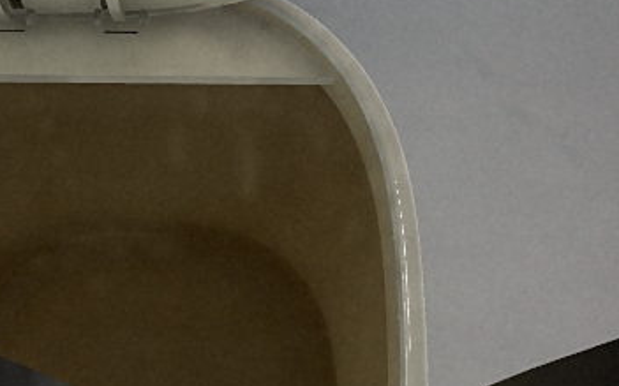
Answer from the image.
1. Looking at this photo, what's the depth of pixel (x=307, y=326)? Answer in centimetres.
28.9 centimetres
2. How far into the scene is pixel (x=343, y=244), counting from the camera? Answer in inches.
9.1 inches
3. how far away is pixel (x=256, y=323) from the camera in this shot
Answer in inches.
11.5 inches
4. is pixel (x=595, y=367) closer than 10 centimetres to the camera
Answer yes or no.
yes
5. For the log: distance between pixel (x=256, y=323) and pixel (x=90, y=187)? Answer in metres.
0.068 metres
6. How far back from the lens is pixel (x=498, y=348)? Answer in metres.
0.293 metres
